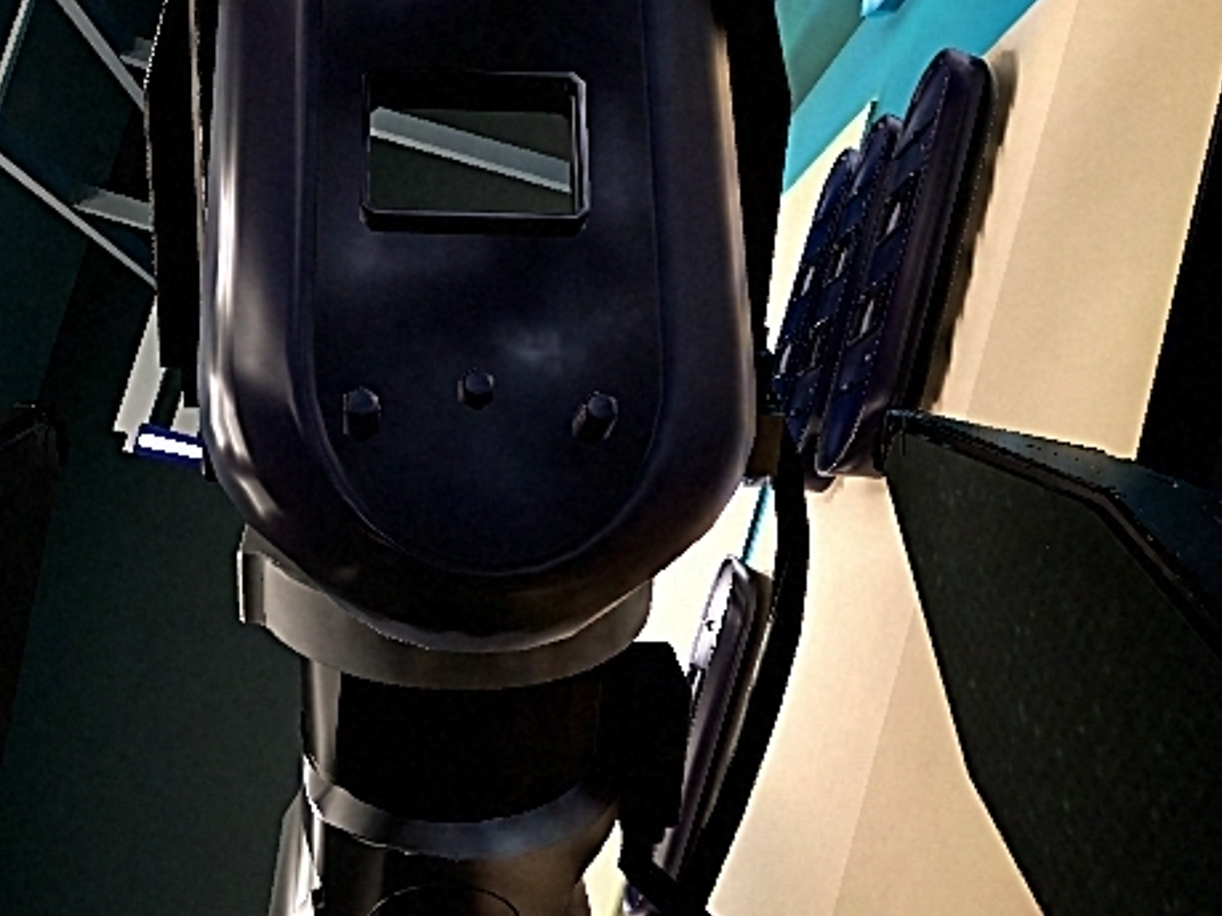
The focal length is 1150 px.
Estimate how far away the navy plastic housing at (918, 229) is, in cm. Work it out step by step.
Actual size ~ 14.7 cm
Endpoints: (854, 476), (965, 53)
Size in the image = sqrt((965 - 854)**2 + (476 - 53)**2) = 437 px
Depth = focal length * actual size / size in the image = 1150 * 14.7 / 437 = 38.7 cm
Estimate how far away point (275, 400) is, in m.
0.115
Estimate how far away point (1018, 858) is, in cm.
8.3
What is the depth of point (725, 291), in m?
0.126
